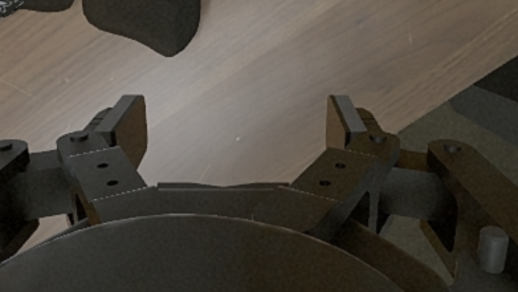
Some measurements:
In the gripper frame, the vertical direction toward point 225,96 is down.
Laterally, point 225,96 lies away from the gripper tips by 1.7 cm to the left.
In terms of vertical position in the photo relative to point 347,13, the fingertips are further down.
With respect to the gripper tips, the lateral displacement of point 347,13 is 7.4 cm to the right.
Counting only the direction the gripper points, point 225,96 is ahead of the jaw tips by 19.5 cm.
